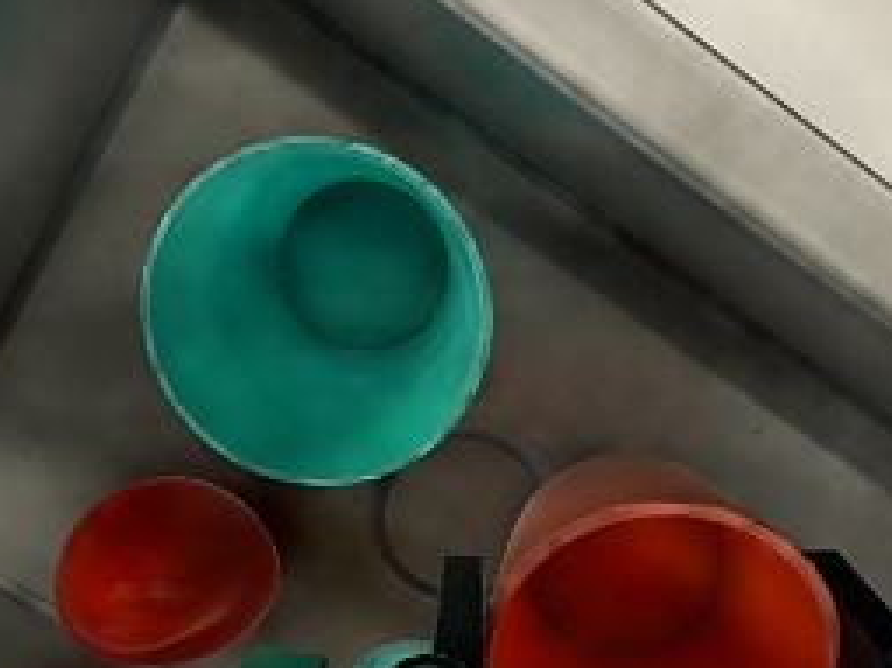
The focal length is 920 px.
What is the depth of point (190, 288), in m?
0.14
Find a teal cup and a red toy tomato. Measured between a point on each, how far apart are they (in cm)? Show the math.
Teal cup: at (348, 344), depth ≈ 19.3 cm
Red toy tomato: at (141, 578), depth ≈ 16.7 cm
Gap across the image ≈ 5.6 cm
Depth gap = 19.3 - 16.7 = 2.6 cm
Straight-line distance = √(gap across the image² + depth gap²) = √(5.6² + 2.6²) = 6.2 cm
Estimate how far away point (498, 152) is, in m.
0.18
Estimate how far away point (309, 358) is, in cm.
17.9
